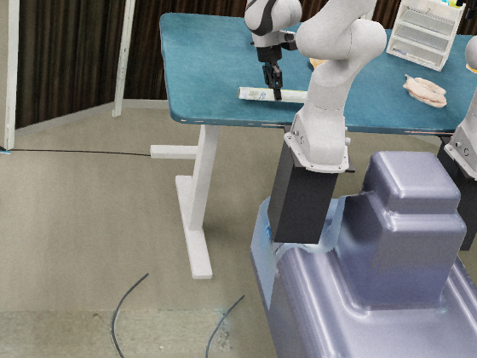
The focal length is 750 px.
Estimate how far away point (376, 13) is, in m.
3.46
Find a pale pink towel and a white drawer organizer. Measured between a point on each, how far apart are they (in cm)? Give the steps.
Pale pink towel: at (413, 85), depth ≈ 249.8 cm
White drawer organizer: at (427, 25), depth ≈ 265.9 cm
Difference in the image plane ≈ 22.7 cm
Depth difference = 265.9 - 249.8 = 16.1 cm
Straight-line distance = sqrt(difference in the image plane^2 + depth difference^2) = sqrt(22.7^2 + 16.1^2) = 27.8 cm
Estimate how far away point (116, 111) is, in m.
3.40
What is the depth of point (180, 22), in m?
2.69
